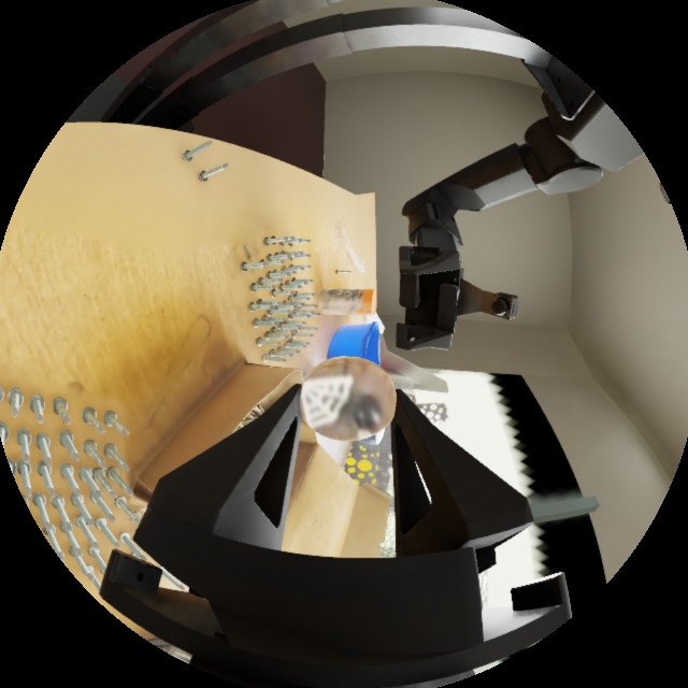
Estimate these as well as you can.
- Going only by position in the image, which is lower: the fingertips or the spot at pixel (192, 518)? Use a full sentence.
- In the image, the spot at pixel (192, 518) appears lower than the fingertips.
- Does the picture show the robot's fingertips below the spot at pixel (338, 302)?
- Yes.
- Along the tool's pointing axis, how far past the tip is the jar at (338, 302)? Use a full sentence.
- The remaining forward travel before the fingers are even with the jar at (338, 302) is 0.404 m.
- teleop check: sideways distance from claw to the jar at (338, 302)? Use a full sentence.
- The left/right gap between the gripper fingers and the jar at (338, 302) measures 0.033 m left.
